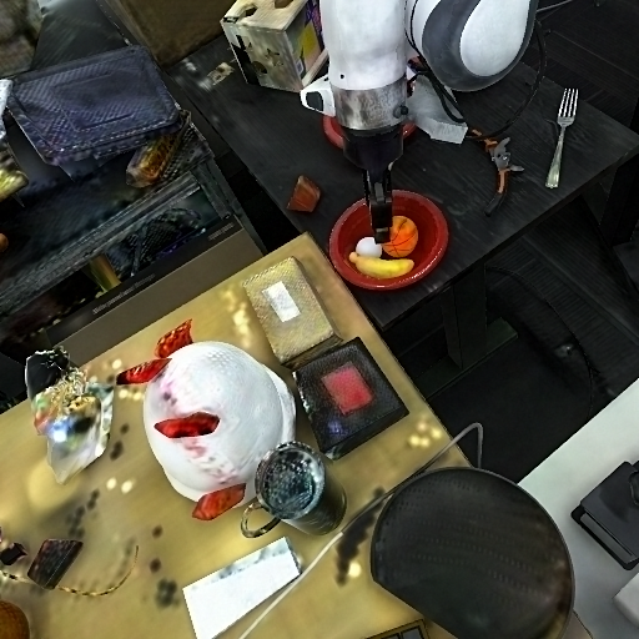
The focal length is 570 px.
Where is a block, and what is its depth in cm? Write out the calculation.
Pixel: (308, 190)
Edges: (299, 210), (311, 182)
Apparent size = √((311 − 299)² + (210 − 182)²) = 30 px
Actual size ≈ 5.2 cm
Depth = focal length × actual size ÷ apparent size = 570 × 5.2 ÷ 30 = 98.8 cm
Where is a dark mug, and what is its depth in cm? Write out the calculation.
Pixel: (281, 481)
Edges: (291, 441), (294, 526)
Apparent size = √((294 − 291)² + (526 − 441)²) = 85 px
Actual size ≈ 9.0 cm
Depth = focal length × actual size ÷ apparent size = 570 × 9.0 ÷ 85 = 60.4 cm
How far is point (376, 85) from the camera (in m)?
0.61
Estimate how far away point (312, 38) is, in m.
1.11
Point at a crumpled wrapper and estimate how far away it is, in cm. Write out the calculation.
Pixel: (54, 381)
Edges: (60, 346), (86, 465)
Apparent size = √((86 − 60)² + (465 − 346)²) = 122 px
Actual size ≈ 17.9 cm
Depth = focal length × actual size ÷ apparent size = 570 × 17.9 ÷ 122 = 83.6 cm
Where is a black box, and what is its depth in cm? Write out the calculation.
Pixel: (335, 396)
Edges: (318, 359), (369, 439)
Apparent size = √((369 − 318)² + (439 − 359)²) = 95 px
Actual size ≈ 12.2 cm
Depth = focal length × actual size ÷ apparent size = 570 × 12.2 ÷ 95 = 73.2 cm
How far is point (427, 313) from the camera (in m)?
1.64
